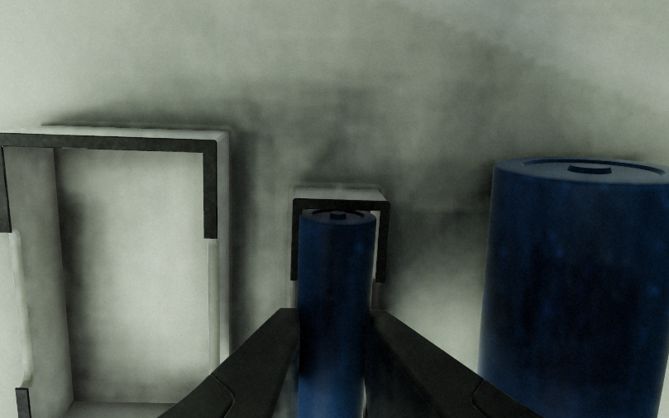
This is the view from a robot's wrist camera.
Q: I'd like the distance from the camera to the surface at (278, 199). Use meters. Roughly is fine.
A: 0.12m
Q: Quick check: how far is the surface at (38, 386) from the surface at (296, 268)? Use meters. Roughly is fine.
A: 0.06m
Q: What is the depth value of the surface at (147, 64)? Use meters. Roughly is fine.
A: 0.11m
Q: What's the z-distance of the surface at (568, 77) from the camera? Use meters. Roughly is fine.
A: 0.12m
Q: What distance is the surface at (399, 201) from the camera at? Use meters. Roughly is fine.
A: 0.12m
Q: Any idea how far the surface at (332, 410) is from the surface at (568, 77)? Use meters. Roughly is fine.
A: 0.08m
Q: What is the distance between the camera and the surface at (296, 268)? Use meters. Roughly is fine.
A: 0.11m
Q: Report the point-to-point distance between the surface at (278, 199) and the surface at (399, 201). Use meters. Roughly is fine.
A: 0.03m
